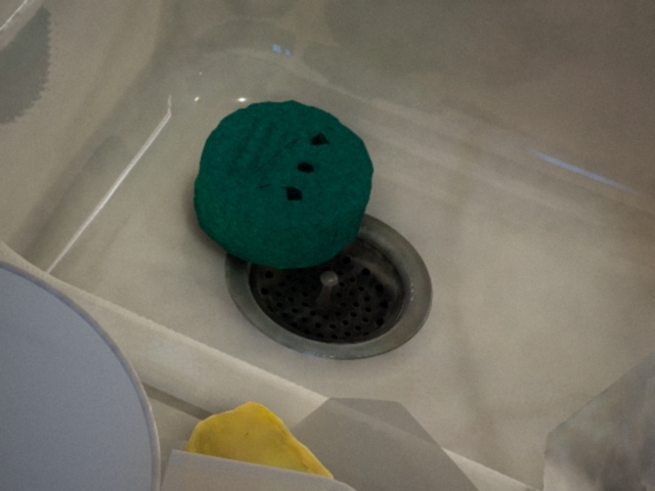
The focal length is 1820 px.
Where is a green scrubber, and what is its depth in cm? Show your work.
Pixel: (265, 210)
Opposite edges: (200, 158), (365, 210)
Size in pixels = sqrt((365 - 200)^2 + (210 - 158)^2) = 173 px
True size: about 9.4 cm
Distance = focal length * true size / size in pixels = 1820 * 9.4 / 173 = 98.9 cm
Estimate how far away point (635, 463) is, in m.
0.68
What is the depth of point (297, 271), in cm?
103.3
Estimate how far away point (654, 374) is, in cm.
67.1
